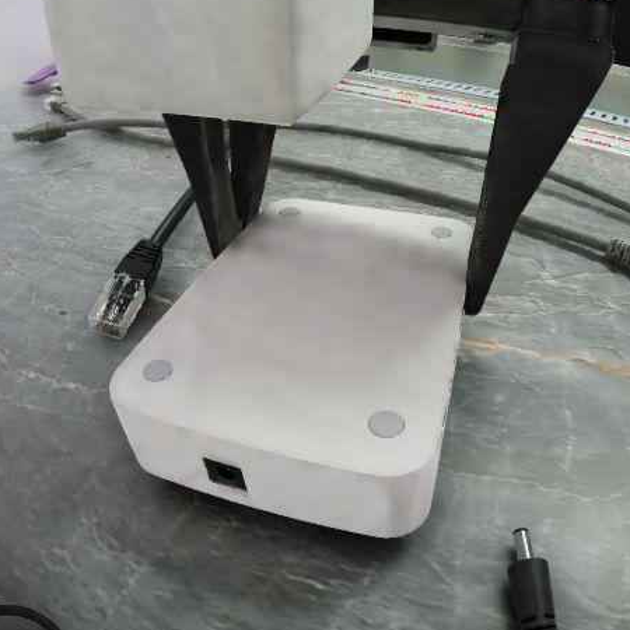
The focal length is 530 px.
the white box near column 282, row 339 camera distance: 11.9 centimetres
camera-nearest of point column 30, row 604 and point column 290, row 153: point column 30, row 604
Euclidean point column 255, row 247–the white box near column 282, row 339: 4.3 centimetres
